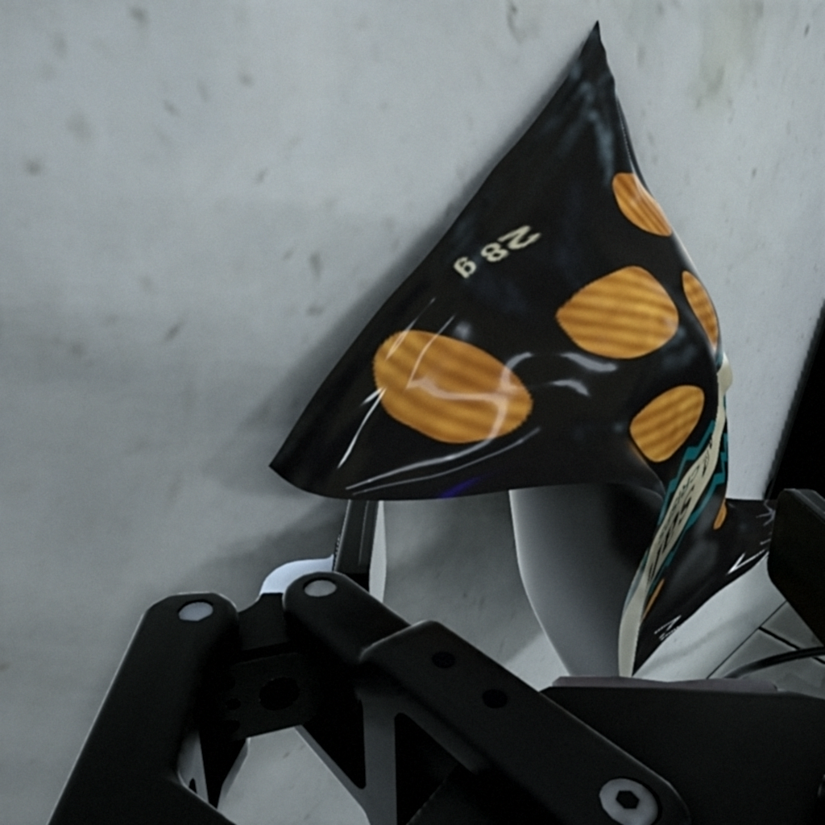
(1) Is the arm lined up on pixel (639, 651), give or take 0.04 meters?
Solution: no
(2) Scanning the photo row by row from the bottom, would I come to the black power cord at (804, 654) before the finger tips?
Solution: yes
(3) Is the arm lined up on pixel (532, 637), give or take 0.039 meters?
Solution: no
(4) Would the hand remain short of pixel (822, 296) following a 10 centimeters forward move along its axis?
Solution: yes
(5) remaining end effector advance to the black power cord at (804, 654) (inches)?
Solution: ~5.9 inches
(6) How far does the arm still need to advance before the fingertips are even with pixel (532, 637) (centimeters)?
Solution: ~5.9 centimeters
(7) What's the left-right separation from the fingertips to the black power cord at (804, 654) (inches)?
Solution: 6.2 inches right
